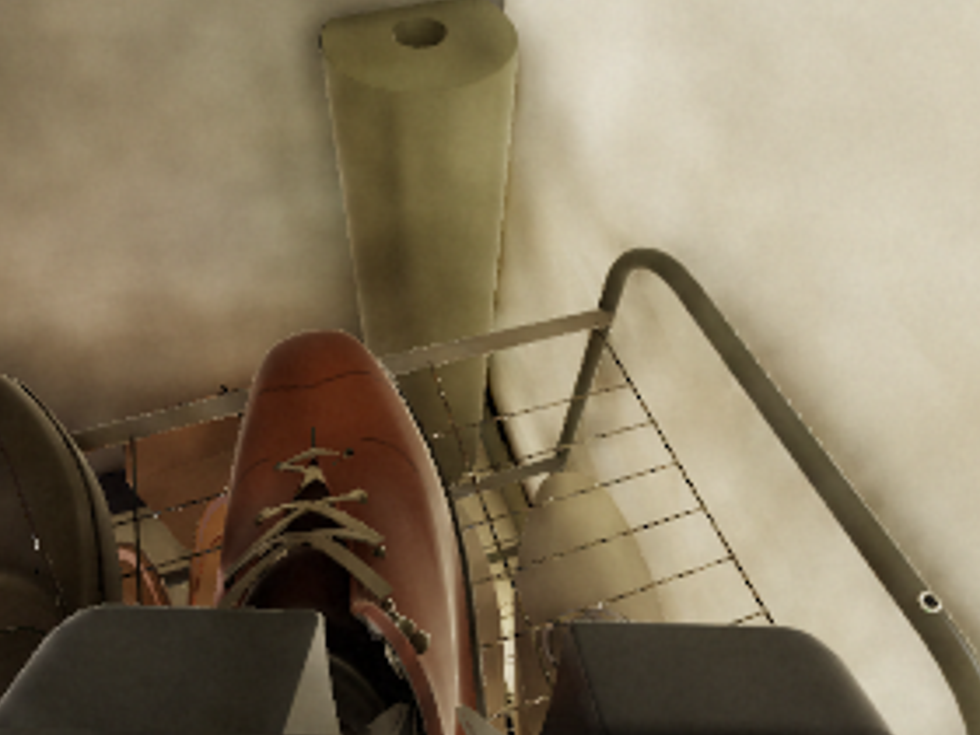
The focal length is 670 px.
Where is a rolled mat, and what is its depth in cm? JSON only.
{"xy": [428, 75], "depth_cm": 44.4}
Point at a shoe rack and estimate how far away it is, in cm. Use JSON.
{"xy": [978, 701], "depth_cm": 22.4}
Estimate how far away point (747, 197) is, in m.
0.304
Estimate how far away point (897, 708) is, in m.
0.287
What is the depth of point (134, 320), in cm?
64.7
